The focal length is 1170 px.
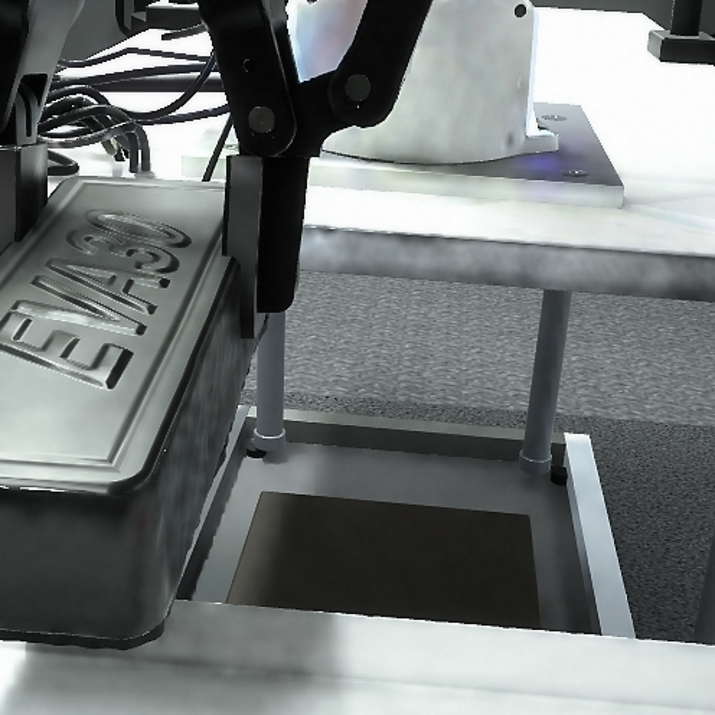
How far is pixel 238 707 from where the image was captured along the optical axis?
216mm

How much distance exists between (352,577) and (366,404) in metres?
0.832

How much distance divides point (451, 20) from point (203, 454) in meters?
0.498

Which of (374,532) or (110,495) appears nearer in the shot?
(110,495)

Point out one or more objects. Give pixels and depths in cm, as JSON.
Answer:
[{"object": "black whiteboard eraser", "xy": [100, 362], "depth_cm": 19.4}]

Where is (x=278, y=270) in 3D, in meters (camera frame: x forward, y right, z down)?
(0.239, -0.016, -0.018)

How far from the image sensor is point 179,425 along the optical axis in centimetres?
18.2

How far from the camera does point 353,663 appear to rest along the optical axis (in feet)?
0.742

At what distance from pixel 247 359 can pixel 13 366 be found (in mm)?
62

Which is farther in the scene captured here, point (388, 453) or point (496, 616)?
point (388, 453)

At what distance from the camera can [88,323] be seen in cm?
20.7

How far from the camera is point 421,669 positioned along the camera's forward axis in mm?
225

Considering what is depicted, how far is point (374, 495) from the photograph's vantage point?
1.759 m

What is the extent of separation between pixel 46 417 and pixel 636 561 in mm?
1648

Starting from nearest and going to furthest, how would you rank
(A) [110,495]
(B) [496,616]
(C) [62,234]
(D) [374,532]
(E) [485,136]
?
(A) [110,495] → (C) [62,234] → (E) [485,136] → (B) [496,616] → (D) [374,532]

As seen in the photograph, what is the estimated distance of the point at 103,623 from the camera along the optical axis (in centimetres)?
17.4

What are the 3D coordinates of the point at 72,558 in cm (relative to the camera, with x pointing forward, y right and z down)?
(16.9, -4.1, 2.9)

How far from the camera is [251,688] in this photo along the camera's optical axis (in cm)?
22.1
